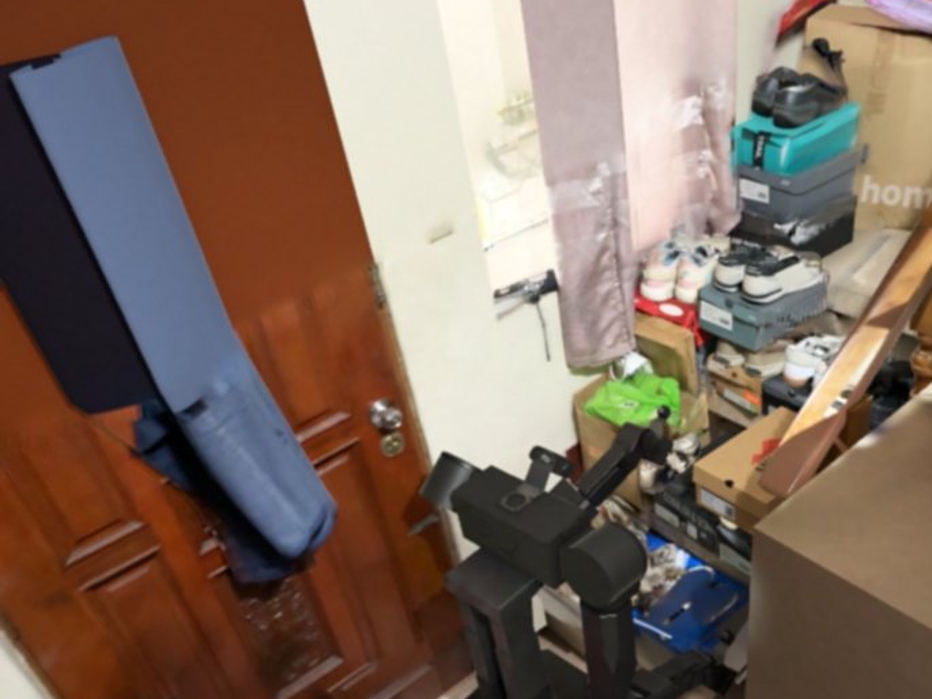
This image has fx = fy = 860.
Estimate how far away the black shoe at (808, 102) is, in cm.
215.0
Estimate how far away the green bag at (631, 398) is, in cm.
228.0
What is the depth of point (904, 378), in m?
1.936
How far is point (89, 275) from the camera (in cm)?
141.1
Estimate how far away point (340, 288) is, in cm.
182.7
